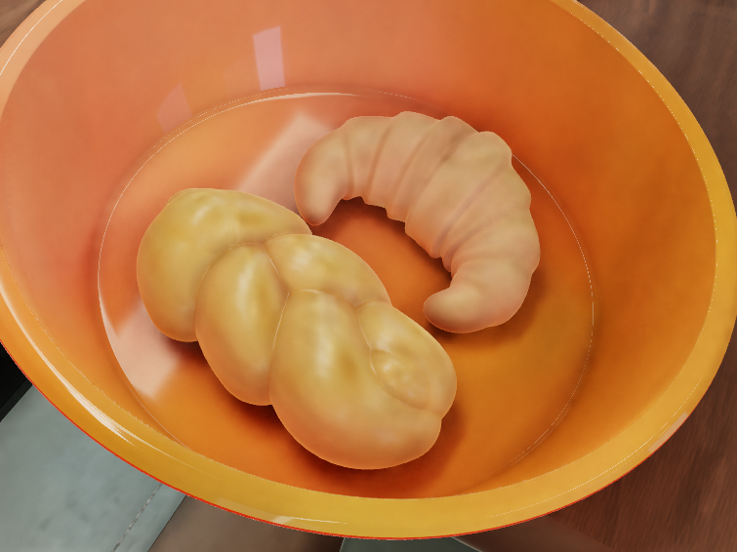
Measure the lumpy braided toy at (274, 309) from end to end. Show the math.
Actual span ≈ 7.4 cm
Edge pixels: (153, 221), (440, 431)
Span in the image = sqrt((440 - 153)^2 + (431 - 221)^2) = 356 px
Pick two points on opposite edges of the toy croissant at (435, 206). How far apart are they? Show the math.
Actual span ≈ 6.0 cm
Edge pixels: (339, 127), (529, 282)
Span in the image = sqrt((529 - 339)^2 + (282 - 127)^2) = 245 px
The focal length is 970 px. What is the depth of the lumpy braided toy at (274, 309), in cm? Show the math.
Depth = focal length * actual span / span in the image = 970 * 7.4 / 356 = 20.2 cm
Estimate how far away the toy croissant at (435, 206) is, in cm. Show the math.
Depth = focal length * actual span / span in the image = 970 * 6.0 / 245 = 23.8 cm
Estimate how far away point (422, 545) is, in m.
0.34
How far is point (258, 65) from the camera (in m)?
0.26
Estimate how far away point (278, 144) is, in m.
0.25
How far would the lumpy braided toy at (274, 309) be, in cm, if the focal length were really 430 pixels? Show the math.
Depth = focal length * actual span / span in the image = 430 * 7.4 / 356 = 8.9 cm
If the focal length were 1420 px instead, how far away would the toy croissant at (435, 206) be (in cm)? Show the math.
Depth = focal length * actual span / span in the image = 1420 * 6.0 / 245 = 34.8 cm
